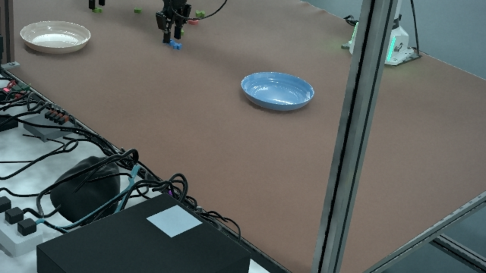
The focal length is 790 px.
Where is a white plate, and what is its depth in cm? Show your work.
Pixel: (59, 31)
Opposite edges: (22, 37), (90, 37)
Span in the image = 90 - 22 = 68 px
Physical span ~ 19.4 cm
Depth = focal length * physical span / span in the image = 790 * 19.4 / 68 = 225.4 cm
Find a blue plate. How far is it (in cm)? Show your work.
Pixel: (266, 92)
Opposite edges: (241, 86), (312, 96)
Span in the image = sqrt((312 - 241)**2 + (96 - 86)**2) = 72 px
Physical span ~ 19.6 cm
Depth = focal length * physical span / span in the image = 790 * 19.6 / 72 = 215.1 cm
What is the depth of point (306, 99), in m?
2.17
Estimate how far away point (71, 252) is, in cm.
140.5
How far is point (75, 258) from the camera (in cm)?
139.3
